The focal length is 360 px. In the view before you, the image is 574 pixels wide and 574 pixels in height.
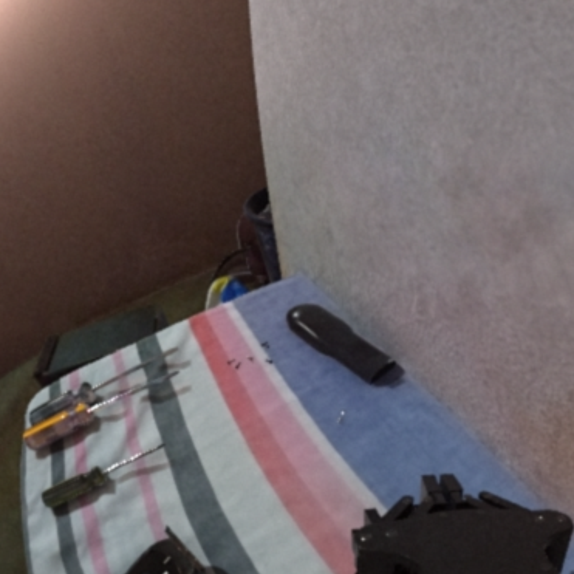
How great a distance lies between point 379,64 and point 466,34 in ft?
0.236

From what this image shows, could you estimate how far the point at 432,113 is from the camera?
0.179 m

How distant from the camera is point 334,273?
0.366 m

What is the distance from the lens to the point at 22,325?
152.0 cm

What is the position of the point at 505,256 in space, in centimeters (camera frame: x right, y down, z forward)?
(11.2, -2.1, 16.5)

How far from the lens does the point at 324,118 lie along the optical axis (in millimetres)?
284

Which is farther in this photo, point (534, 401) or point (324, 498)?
point (324, 498)

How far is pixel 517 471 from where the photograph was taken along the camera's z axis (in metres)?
0.191

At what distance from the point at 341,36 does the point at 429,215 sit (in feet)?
0.498

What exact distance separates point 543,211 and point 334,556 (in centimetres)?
22.9

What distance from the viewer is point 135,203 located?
1583mm

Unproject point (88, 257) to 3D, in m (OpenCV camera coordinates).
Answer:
(-0.954, -0.179, 1.580)

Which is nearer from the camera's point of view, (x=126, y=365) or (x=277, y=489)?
(x=277, y=489)

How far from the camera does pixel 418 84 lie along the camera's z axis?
17.9 centimetres

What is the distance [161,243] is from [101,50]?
975 mm

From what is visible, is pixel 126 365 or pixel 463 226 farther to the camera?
pixel 126 365

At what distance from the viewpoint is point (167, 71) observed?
1362 millimetres
